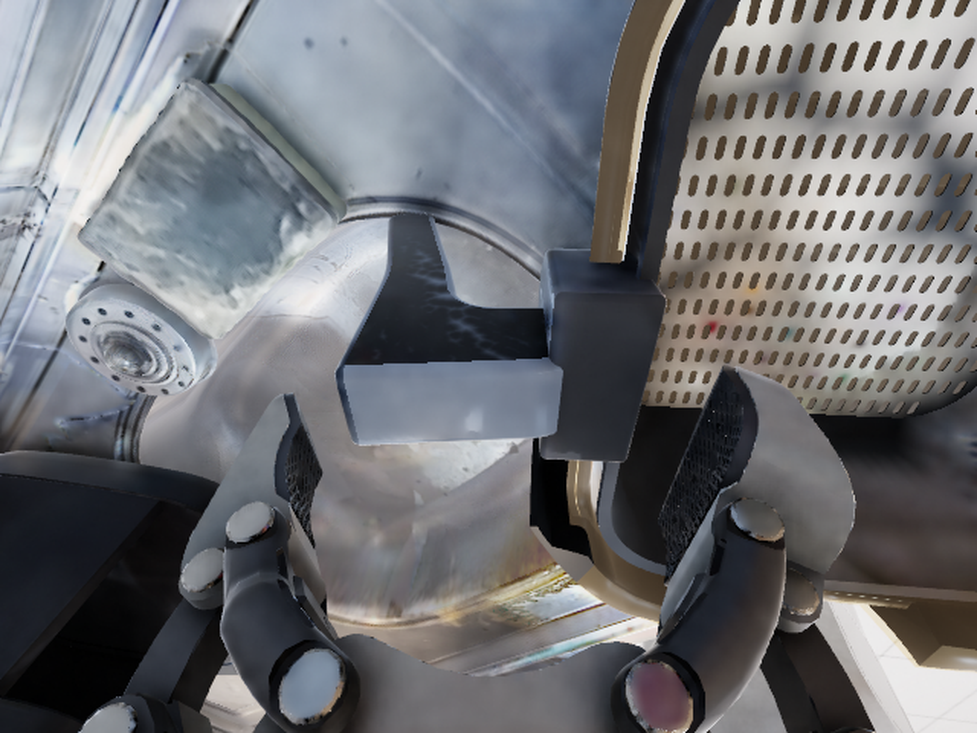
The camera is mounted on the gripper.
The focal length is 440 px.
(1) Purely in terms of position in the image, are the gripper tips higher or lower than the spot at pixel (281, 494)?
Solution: higher
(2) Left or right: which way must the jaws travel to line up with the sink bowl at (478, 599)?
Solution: left
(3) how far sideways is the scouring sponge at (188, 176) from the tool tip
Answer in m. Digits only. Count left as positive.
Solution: 0.145
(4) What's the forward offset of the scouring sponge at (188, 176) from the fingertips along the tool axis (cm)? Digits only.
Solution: 11.0
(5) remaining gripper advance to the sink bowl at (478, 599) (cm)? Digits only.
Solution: 7.4
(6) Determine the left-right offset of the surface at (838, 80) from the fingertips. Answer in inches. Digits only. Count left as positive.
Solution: -4.9
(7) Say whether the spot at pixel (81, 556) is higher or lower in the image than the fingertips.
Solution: lower
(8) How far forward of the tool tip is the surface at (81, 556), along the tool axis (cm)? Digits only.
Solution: 2.6
